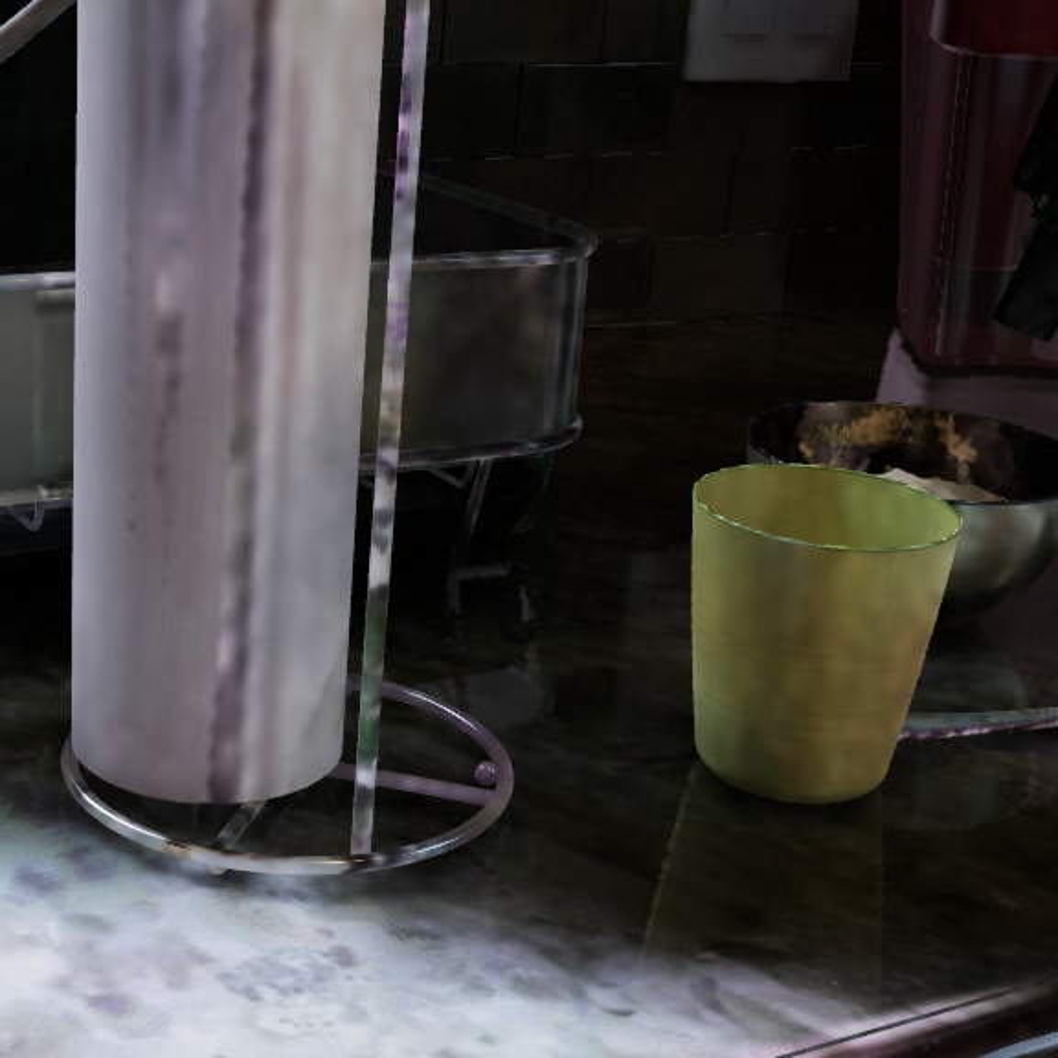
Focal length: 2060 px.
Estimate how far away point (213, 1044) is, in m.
0.469
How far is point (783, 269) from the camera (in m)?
1.203
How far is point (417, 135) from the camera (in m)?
0.479
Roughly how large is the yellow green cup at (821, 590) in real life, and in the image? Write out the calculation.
Physical size ≈ 10.6 cm
Edges: (808, 804), (830, 466)
Size in pixels = √((830 − 808)² + (804 − 466)²) = 339 px
